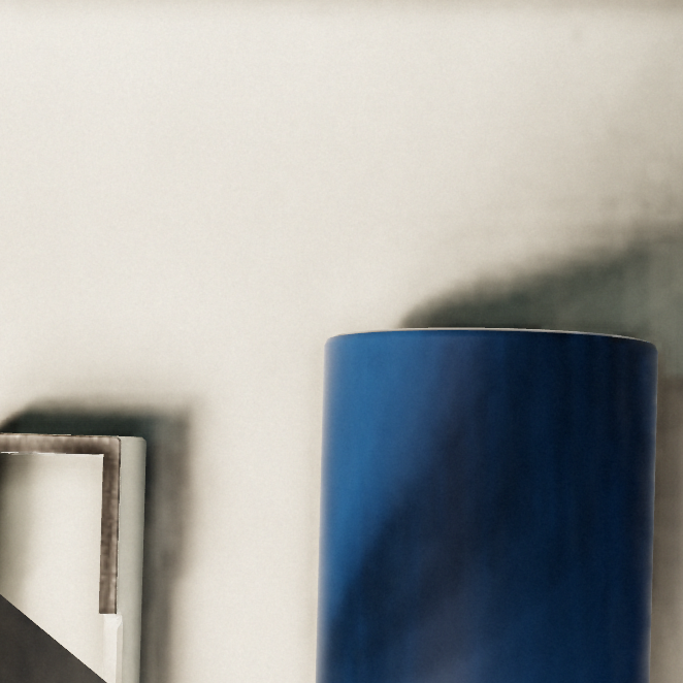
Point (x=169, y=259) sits 6.1 in from the camera.
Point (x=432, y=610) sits 4.7 in from the camera.
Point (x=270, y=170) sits 6.1 in from the camera.
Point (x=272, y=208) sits 6.1 in from the camera.
